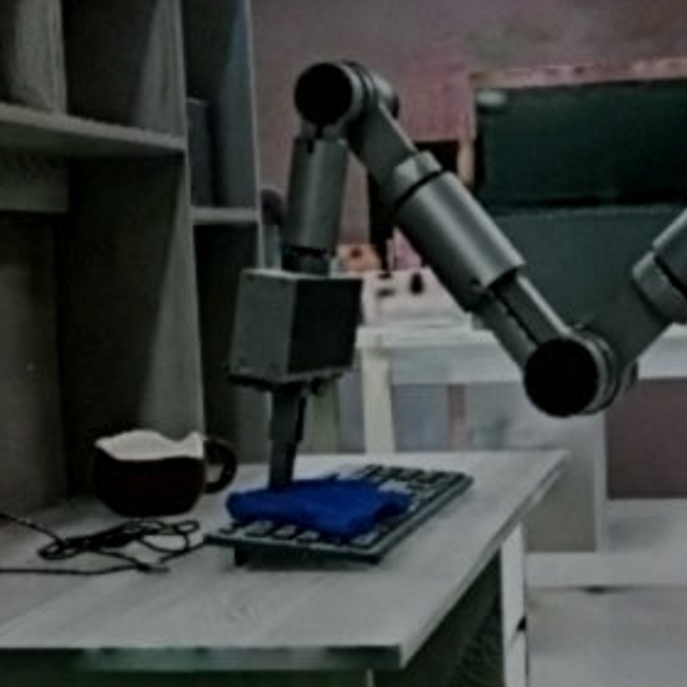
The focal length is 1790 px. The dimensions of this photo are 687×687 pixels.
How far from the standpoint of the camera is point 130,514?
1617 mm

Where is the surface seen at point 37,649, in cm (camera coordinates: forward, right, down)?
(107.0, -18.3, 18.3)

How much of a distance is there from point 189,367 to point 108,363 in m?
0.083

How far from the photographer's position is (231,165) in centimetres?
200.7

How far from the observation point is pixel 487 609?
1.721 metres

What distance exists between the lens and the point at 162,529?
1356 millimetres

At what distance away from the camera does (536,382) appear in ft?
4.420

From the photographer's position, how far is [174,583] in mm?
1268

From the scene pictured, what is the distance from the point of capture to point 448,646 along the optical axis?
68.15 inches

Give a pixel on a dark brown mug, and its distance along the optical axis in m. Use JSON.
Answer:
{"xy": [155, 465], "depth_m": 1.600}

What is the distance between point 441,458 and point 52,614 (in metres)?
0.874

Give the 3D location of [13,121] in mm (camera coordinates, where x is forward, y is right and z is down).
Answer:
(1348, -242, -162)

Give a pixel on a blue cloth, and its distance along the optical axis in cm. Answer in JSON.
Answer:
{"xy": [311, 512], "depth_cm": 130.1}

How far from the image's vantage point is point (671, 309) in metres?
1.332

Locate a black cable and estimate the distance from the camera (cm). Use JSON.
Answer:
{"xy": [116, 534], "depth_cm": 139.1}

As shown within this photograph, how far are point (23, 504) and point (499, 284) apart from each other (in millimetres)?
570
